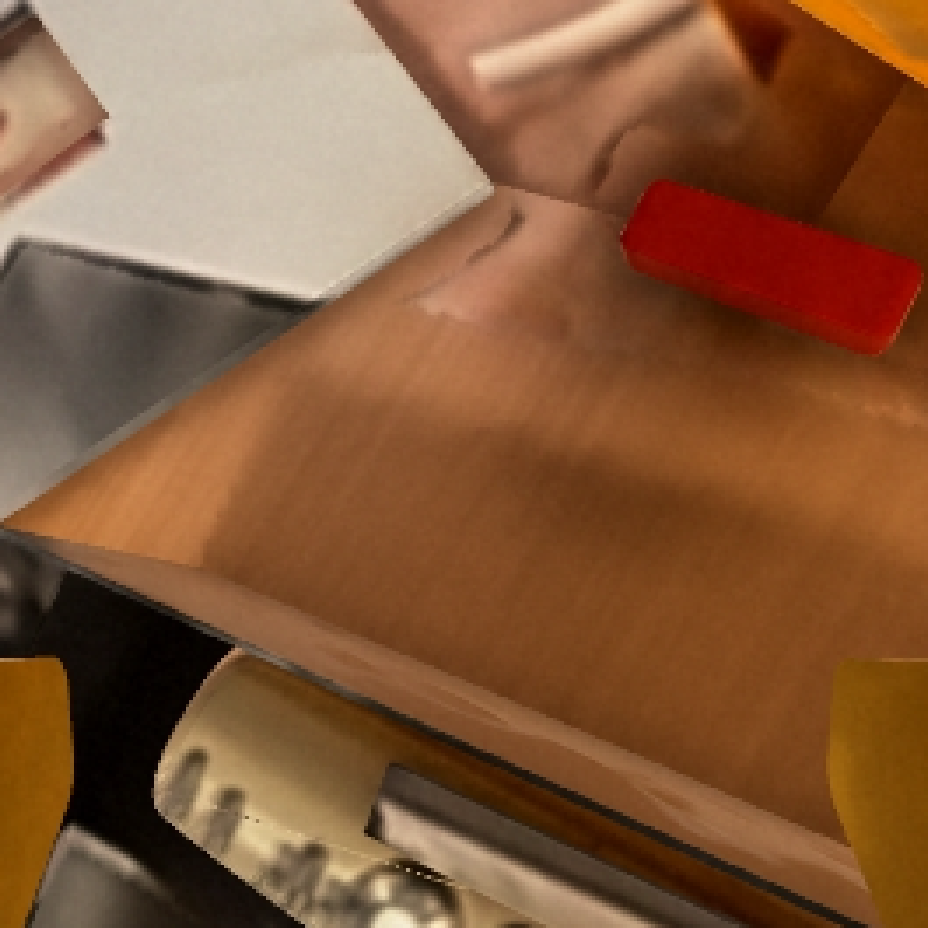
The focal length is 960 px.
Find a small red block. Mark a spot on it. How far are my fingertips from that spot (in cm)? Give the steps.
Where the fingertips would meet: at (451, 708), depth: about 9.7 cm
Small red block: at (831, 302), depth: about 17.3 cm
Ahead = object depth - fingertip depth = 17.3 - 9.7 = 7.6 cm
Right of the fingertips: about 6.9 cm
Down from the fingertips: about -5.2 cm
Straight-line distance = sqrt(ahead^2 + right^2 + down^2) = sqrt(7.6^2 + 6.9^2 + (-5.2)^2) = 11.5 cm
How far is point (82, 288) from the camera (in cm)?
22.9
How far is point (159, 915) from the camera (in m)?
0.191
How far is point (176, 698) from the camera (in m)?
0.200
